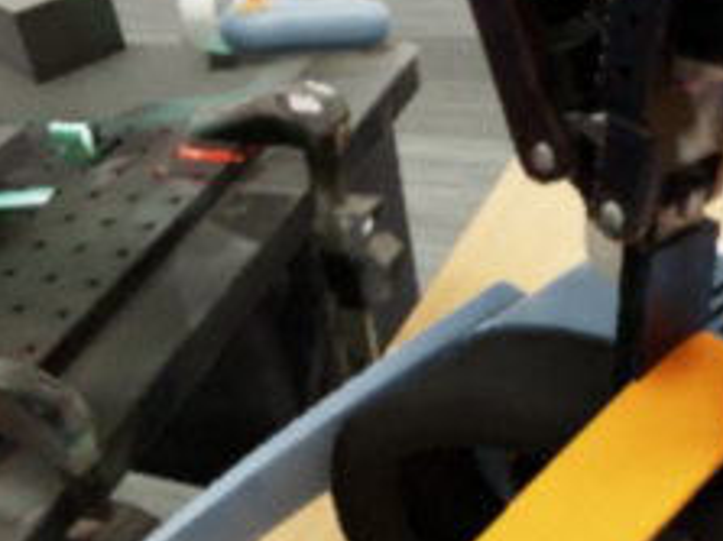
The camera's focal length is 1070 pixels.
The distance from the dark box at 76,11 to the hand controller at 303,24 is 0.171 m.
Between the spot at pixel 701,354 and the spot at pixel 371,516, the distance is 0.097 m.
The camera is separated from the dark box at 76,11 by 0.764 m.
Between the spot at pixel 520,425 and the spot at pixel 254,484, the distance is 0.063 m.
The distance between the lens and the hand controller at 303,24 is 0.719 m.
Between the spot at pixel 520,425 and the spot at pixel 390,183, the nearer to the camera turns out to be the spot at pixel 520,425.
